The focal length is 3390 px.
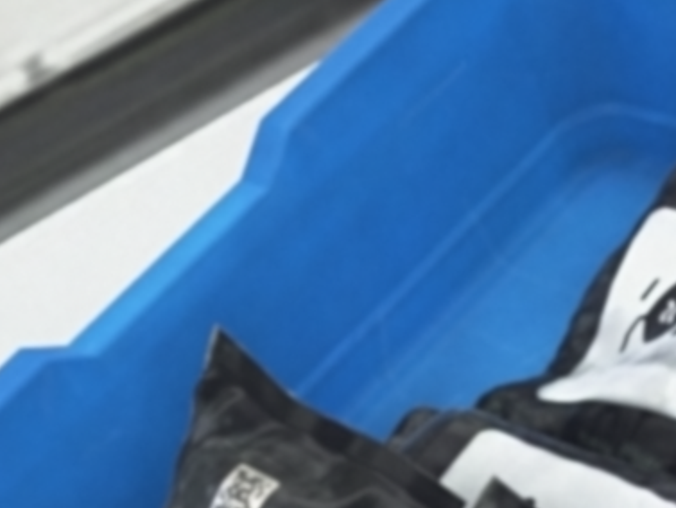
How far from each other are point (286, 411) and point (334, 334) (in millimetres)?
83

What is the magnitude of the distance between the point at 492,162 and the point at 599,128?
0.036 metres

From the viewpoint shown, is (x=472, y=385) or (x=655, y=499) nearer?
(x=655, y=499)

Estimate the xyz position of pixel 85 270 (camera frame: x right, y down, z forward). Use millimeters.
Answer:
(-73, 5, 974)

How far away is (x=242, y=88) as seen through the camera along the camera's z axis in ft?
7.650

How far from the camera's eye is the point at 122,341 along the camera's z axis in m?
0.838

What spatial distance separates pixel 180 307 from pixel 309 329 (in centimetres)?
4.4

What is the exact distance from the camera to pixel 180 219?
3.211 feet

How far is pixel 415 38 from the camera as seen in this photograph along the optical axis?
0.887 metres

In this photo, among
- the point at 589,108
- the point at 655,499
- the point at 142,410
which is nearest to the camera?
the point at 655,499

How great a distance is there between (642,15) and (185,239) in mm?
141

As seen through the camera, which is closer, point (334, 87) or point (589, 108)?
point (334, 87)

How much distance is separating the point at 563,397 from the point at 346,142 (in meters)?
0.095

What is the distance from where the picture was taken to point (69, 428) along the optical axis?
2.715 feet

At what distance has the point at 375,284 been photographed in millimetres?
889

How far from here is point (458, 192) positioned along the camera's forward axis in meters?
0.905

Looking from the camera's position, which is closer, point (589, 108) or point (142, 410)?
point (142, 410)

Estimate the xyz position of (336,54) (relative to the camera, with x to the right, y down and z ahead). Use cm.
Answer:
(0.0, -5.2, 88.1)

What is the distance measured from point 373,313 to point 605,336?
0.230 ft

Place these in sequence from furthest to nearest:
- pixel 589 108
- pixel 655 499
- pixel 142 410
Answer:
pixel 589 108 → pixel 142 410 → pixel 655 499

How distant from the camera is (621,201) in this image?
92.1 cm

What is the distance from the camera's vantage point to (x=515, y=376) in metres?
0.880

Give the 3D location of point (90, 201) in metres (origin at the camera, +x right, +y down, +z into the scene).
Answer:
(-0.073, -0.015, 0.998)
